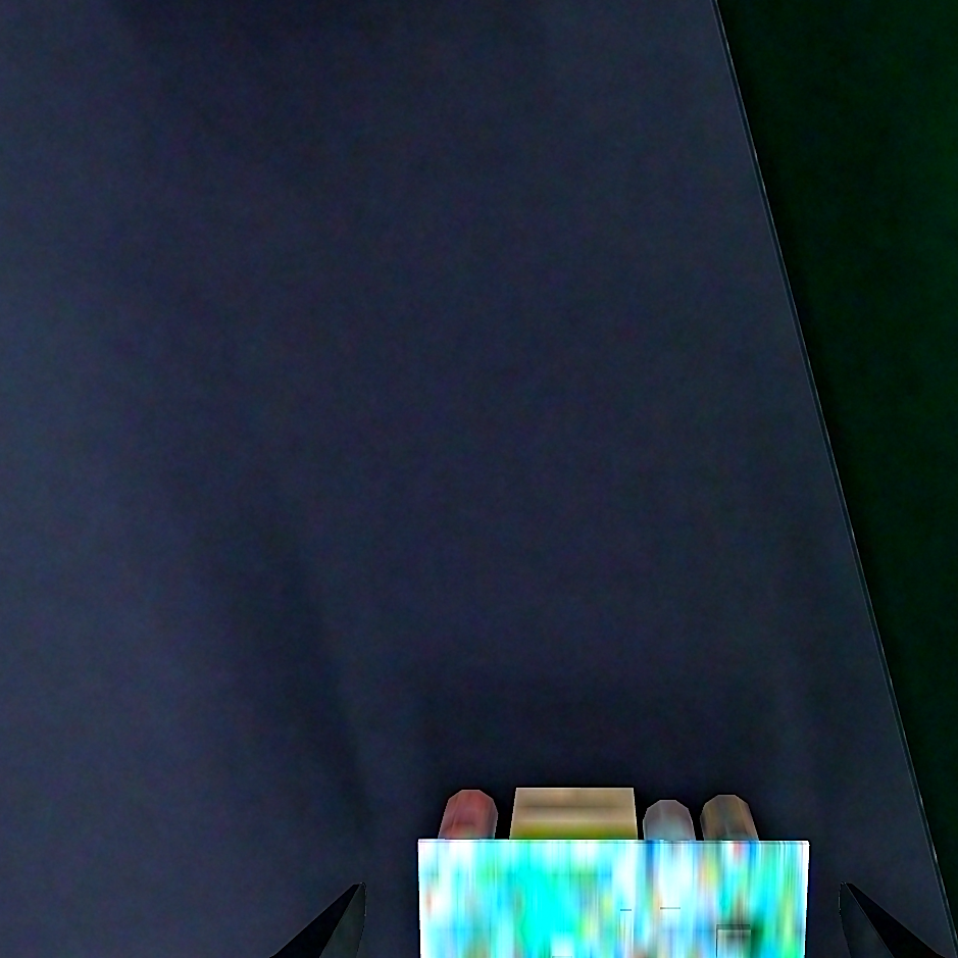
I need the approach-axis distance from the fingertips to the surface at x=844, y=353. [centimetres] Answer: 3.2 cm
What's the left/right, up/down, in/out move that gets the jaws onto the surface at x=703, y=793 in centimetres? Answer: 1.8 cm right, then 1.2 cm up, then 0.7 cm forward
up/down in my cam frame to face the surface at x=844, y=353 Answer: Up
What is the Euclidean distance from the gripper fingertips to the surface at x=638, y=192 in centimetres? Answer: 11.6 cm
